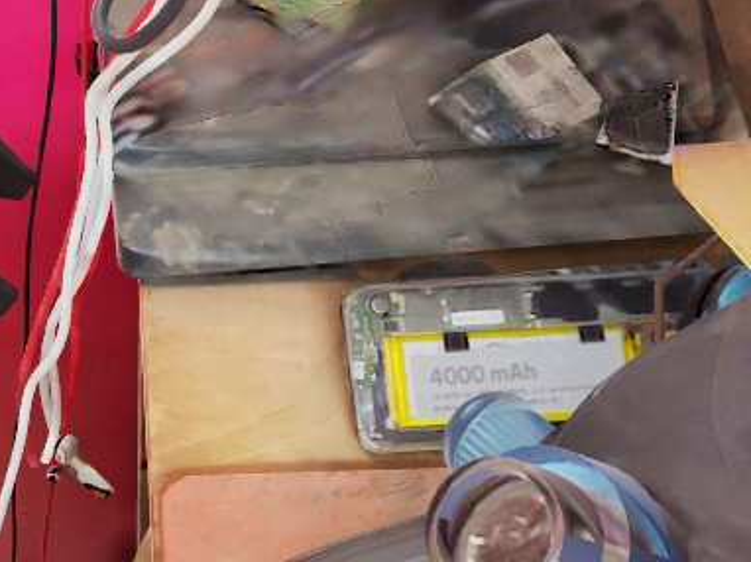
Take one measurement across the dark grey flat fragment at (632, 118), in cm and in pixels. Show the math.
Actual size ≈ 2.6 cm
Edges: (607, 115), (674, 123)
Size in pixels = sqrt((674 - 607)^2 + (123 - 115)^2) = 67 px
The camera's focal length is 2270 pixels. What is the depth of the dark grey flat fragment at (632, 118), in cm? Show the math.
Distance = focal length * actual size / size in pixels = 2270 * 2.6 / 67 = 88.1 cm
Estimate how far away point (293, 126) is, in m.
0.91
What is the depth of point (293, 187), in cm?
90.9
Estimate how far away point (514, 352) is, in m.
0.87
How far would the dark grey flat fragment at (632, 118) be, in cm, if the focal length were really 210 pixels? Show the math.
Distance = focal length * actual size / size in pixels = 210 * 2.6 / 67 = 8.1 cm
